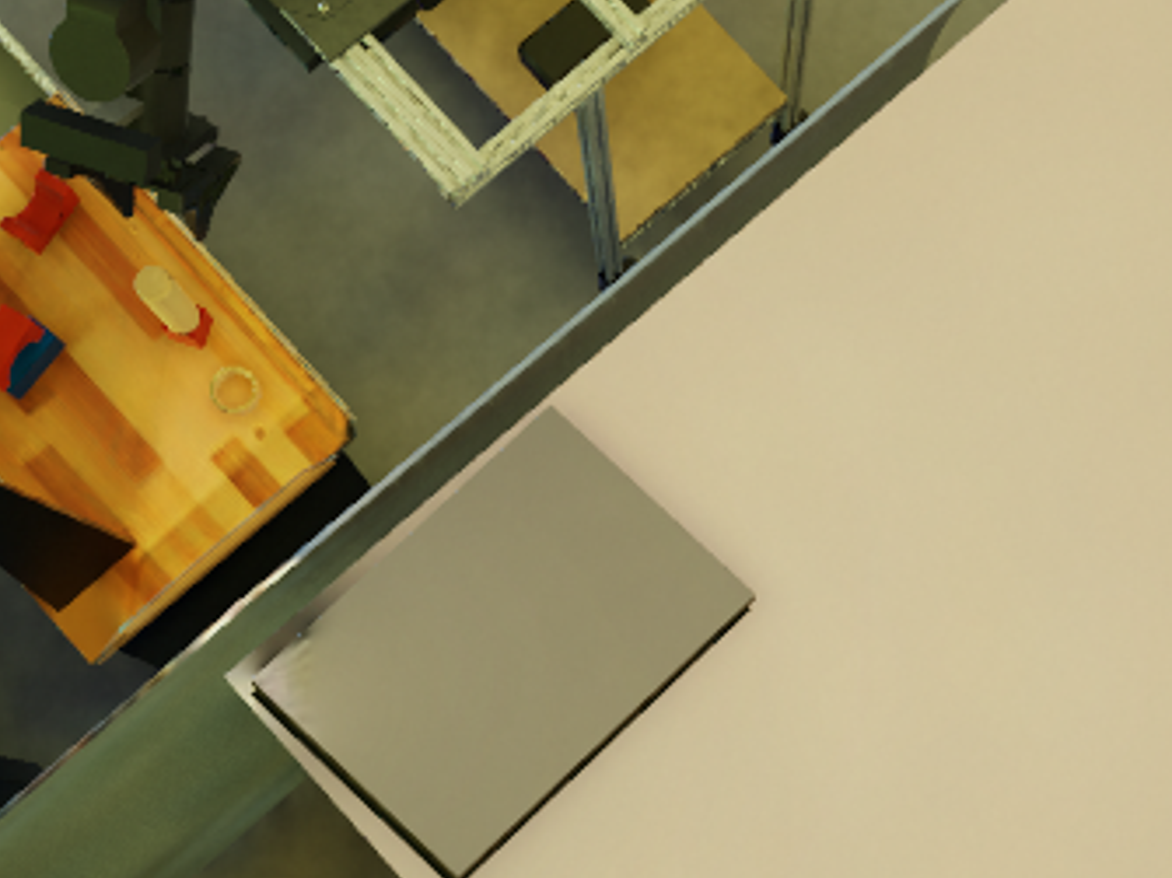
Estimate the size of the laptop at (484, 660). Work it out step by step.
Actual size ≈ 30.8 cm
Opposite edges: (350, 789), (654, 499)
Apparent size = √((654 − 350)² + (789 − 499)²) = 420 px
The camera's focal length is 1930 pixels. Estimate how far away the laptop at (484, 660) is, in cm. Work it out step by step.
Depth = focal length × actual size ÷ apparent size = 1930 × 30.8 ÷ 420 = 141.5 cm
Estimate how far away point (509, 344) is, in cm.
217.9
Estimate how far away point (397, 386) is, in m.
2.17
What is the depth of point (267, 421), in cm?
161.3
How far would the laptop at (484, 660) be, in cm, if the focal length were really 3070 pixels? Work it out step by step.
Depth = focal length × actual size ÷ apparent size = 3070 × 30.8 ÷ 420 = 225.1 cm
